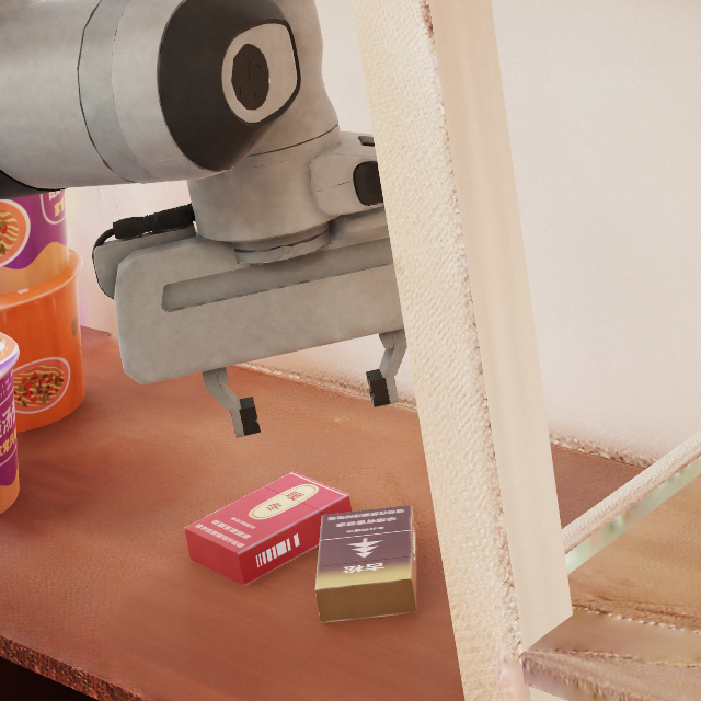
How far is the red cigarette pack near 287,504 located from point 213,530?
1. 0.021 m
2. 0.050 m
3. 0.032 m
2.
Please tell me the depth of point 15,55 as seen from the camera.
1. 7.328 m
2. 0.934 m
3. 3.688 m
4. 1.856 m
2.
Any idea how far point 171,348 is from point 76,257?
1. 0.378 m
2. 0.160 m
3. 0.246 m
1.
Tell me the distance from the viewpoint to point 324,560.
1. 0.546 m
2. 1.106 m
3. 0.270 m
2.
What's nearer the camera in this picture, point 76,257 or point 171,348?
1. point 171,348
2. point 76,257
1.
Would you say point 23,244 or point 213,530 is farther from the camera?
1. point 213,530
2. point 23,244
2.
